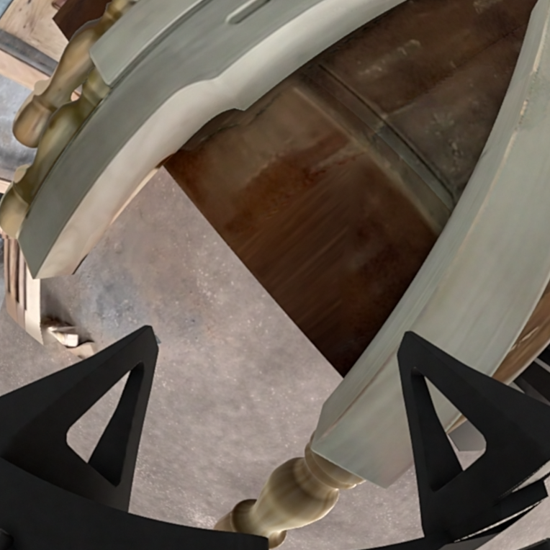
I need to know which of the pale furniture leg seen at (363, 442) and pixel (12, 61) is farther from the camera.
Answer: Pixel (12, 61)
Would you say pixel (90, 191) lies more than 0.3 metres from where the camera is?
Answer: Nope
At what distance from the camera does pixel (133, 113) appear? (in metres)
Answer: 0.176 metres
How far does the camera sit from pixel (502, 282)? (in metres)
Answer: 0.135 metres
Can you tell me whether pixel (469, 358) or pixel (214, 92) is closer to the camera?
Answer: Pixel (469, 358)
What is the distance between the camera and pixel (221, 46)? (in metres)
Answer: 0.157 metres
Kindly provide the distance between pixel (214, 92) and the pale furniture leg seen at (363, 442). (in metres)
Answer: 0.264 metres
